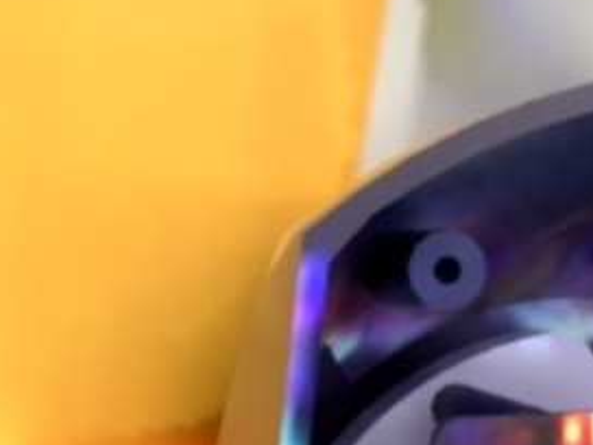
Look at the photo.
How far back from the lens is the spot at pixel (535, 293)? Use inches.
5.6 in
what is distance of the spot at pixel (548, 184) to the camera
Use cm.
12.8 cm
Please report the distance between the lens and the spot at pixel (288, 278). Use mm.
107 mm
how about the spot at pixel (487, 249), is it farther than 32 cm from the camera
No
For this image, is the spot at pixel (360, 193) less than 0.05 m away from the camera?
No
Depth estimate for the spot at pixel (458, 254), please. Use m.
0.114 m
